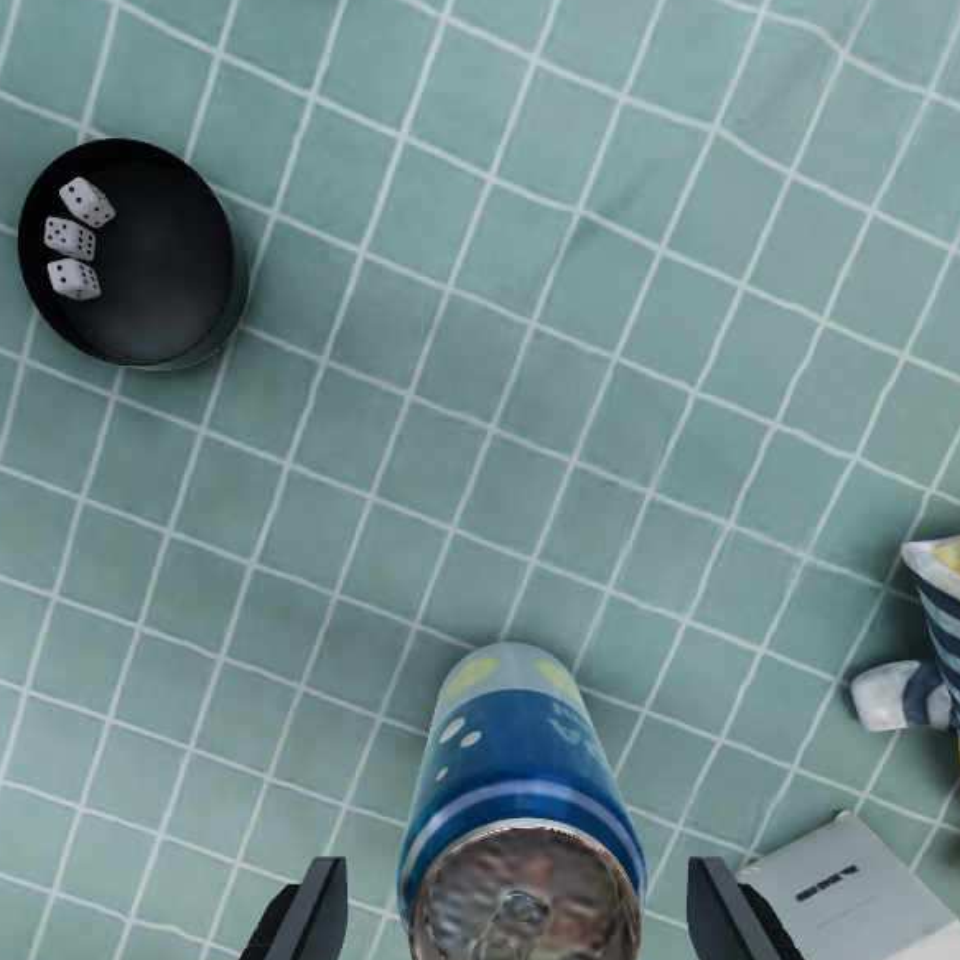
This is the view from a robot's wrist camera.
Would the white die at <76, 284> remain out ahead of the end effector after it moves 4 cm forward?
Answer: Yes.
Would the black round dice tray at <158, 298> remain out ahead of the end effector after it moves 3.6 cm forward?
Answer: Yes.
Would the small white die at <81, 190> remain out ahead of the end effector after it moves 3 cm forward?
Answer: Yes.
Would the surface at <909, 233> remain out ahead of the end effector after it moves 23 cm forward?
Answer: No.
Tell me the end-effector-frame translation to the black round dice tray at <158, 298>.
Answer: 14.4 cm left, then 17.5 cm up, then 9.0 cm forward.
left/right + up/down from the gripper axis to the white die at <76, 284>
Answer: 16.8 cm left, then 17.6 cm up.
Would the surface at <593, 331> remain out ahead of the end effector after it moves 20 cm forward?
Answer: No.
